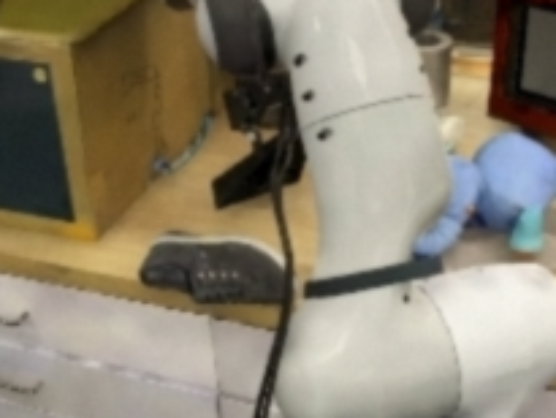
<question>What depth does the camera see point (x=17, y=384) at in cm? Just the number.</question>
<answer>154</answer>
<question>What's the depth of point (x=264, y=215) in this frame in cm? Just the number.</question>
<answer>144</answer>
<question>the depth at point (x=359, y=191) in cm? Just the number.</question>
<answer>69</answer>
